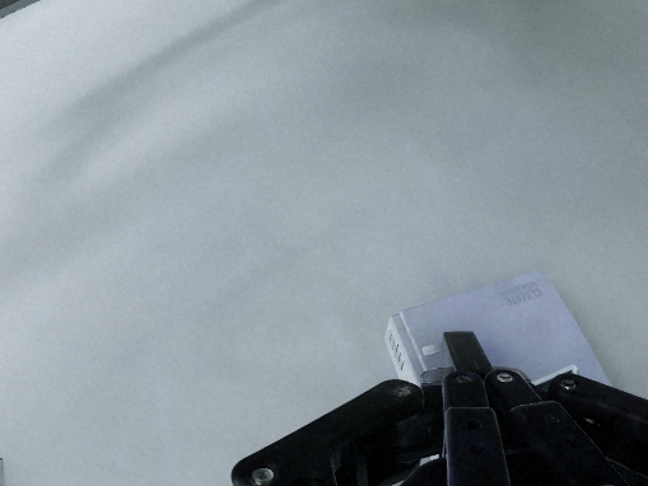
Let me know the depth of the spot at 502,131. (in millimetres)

309 millimetres

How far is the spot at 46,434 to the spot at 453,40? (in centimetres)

45.8 centimetres

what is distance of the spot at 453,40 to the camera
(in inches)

16.1 inches

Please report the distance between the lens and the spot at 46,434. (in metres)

0.192 metres

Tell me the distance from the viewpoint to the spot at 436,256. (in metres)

0.242 metres

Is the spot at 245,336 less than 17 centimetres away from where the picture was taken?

No

